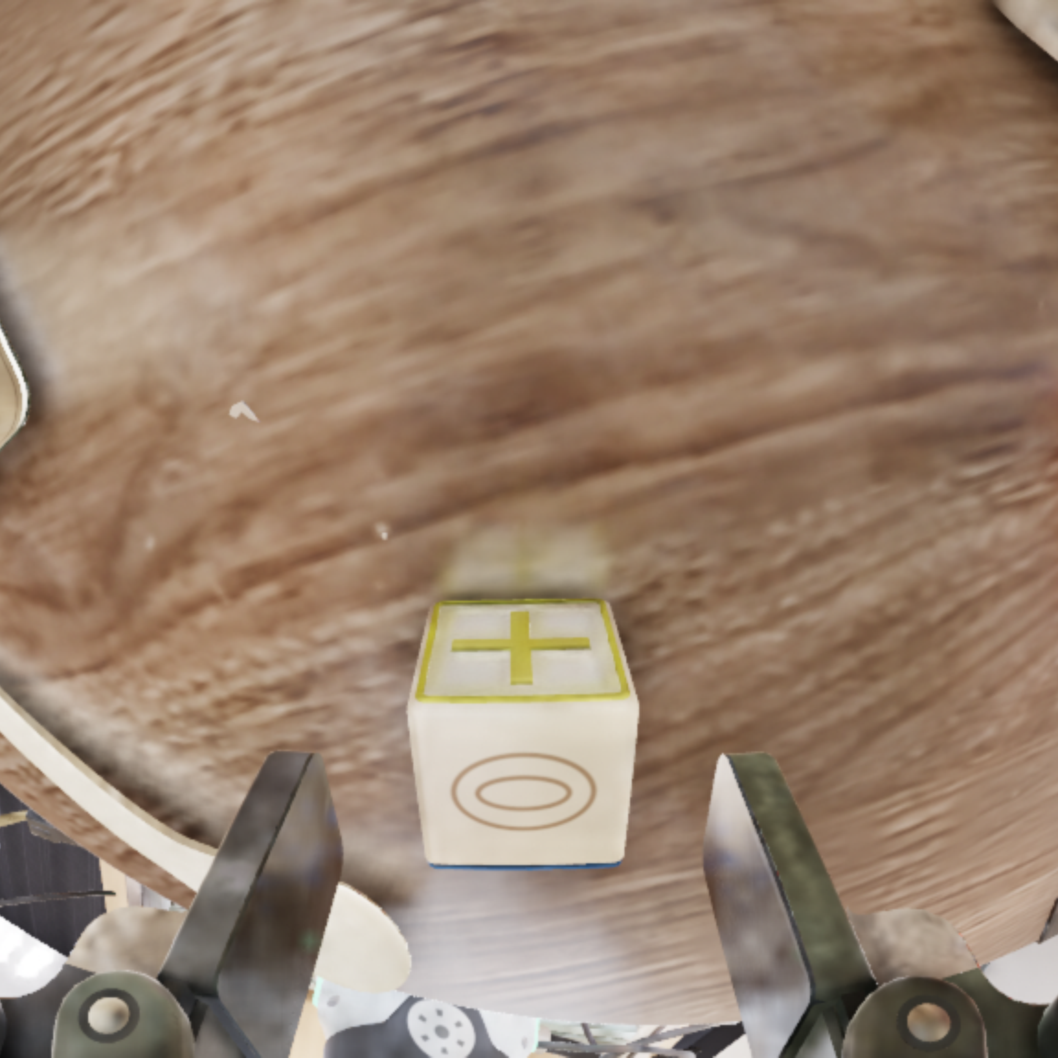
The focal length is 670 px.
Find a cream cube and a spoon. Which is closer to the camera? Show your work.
Cream cube: pixel (482, 759), depth ≈ 8.3 cm
Spoon: pixel (182, 853), depth ≈ 11.7 cm
Depths: 8.3 < 11.7
Closer to the camera: cream cube
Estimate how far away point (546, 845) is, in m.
0.088
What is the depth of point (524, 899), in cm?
13.3
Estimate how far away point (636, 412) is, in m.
0.099
